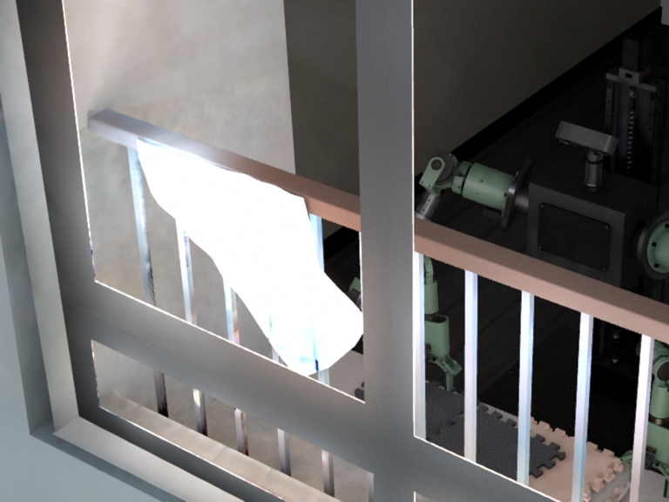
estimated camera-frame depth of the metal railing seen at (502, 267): 3.3 m
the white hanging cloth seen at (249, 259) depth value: 3.7 m
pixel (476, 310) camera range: 3.4 m
